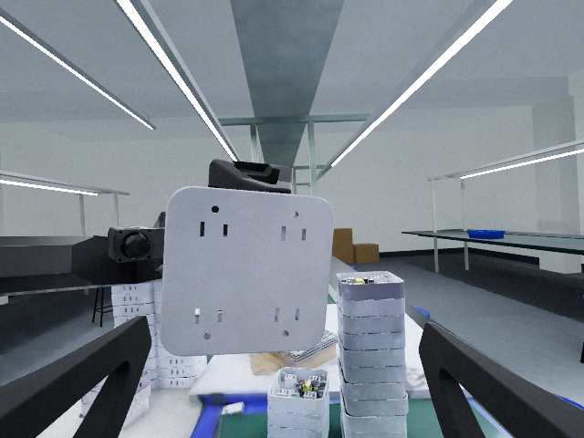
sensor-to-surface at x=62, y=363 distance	72 mm.
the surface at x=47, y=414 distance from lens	64 mm.
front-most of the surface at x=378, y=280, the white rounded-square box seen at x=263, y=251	The white rounded-square box seen at x=263, y=251.
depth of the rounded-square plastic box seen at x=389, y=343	440 mm.
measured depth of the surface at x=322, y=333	180 mm.
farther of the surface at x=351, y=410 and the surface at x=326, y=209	The surface at x=351, y=410.
